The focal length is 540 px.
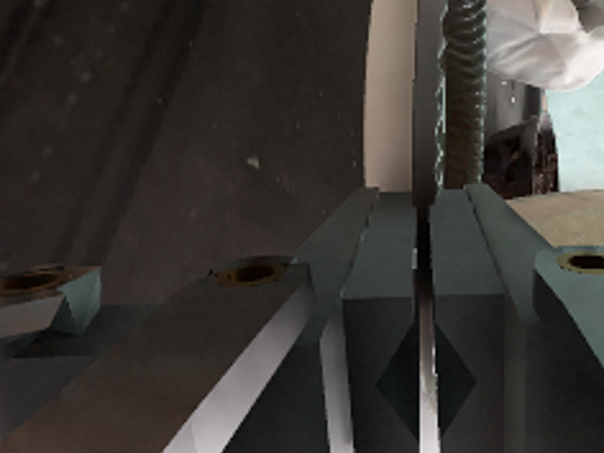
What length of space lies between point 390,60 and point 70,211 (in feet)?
0.270

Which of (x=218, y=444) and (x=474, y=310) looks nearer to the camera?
(x=218, y=444)

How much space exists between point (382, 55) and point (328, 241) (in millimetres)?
54

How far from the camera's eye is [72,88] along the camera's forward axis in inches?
5.40

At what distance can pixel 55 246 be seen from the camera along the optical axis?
0.140 metres

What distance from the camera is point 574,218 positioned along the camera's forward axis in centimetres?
29.1

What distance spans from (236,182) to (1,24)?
0.264ft

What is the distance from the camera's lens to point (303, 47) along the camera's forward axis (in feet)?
0.758

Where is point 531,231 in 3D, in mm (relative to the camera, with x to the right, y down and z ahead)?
(32, 1, 70)

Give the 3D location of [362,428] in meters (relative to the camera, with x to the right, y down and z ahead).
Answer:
(0.007, 0.023, 0.061)

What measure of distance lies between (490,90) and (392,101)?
0.457 metres

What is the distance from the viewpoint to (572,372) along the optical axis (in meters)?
0.041

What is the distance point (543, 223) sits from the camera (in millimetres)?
300

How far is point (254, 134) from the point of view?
20.0cm

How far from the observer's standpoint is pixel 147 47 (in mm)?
150

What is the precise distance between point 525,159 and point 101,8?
1.283 feet

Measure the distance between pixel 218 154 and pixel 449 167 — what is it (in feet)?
0.364

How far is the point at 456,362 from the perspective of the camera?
0.067 metres

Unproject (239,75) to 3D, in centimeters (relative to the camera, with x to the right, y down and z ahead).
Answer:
(-1.9, -5.0, 19.0)
